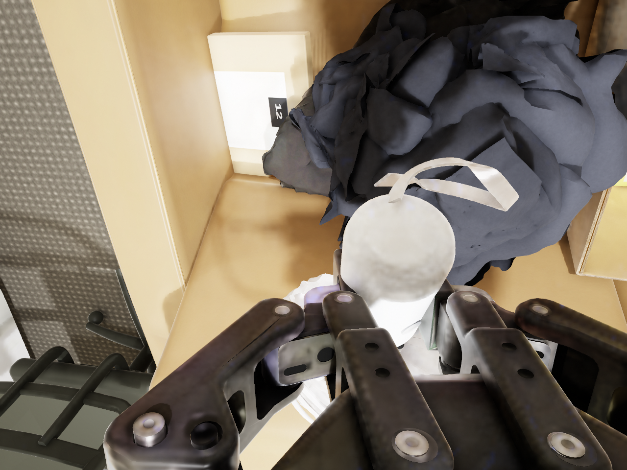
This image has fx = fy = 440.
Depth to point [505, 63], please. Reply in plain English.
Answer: In camera coordinates, point [505, 63] has a depth of 35.5 cm.
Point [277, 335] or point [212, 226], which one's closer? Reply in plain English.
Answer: In the comparison between point [212, 226] and point [277, 335], the closer to the camera is point [277, 335].
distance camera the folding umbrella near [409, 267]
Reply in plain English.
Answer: From the viewpoint of this photo, the folding umbrella near [409, 267] is 11.9 cm away.
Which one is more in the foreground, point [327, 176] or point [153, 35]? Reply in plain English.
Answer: Comparing point [327, 176] and point [153, 35], the smaller distance from the camera belongs to point [153, 35].
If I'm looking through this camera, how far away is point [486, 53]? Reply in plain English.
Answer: Relative to the camera, point [486, 53] sits at a depth of 35.7 cm.
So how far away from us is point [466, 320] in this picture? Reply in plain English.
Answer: The distance between the camera and point [466, 320] comes out to 11.5 cm.
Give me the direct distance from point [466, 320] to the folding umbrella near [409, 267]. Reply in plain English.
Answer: Measured in 3D, the distance from point [466, 320] to the folding umbrella near [409, 267] is 2.0 cm.
